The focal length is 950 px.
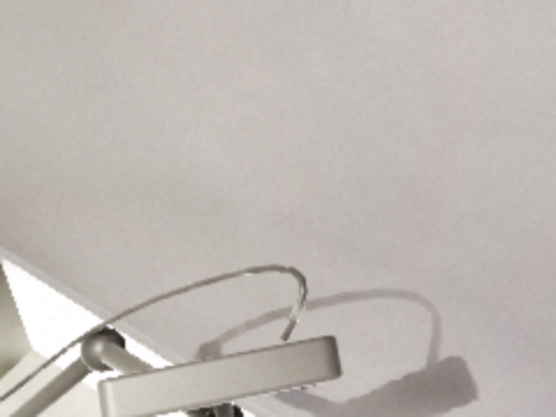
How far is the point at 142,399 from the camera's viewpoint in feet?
2.215

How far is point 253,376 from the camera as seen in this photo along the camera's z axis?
685 mm

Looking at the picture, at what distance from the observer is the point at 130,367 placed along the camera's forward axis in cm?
91.7

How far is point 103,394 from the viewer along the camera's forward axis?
0.676m

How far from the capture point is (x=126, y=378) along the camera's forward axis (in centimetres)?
67.7

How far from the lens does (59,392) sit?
1034 mm

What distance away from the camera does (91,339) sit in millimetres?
992

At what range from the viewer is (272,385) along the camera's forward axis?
685 millimetres

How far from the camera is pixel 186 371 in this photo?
68.1 centimetres
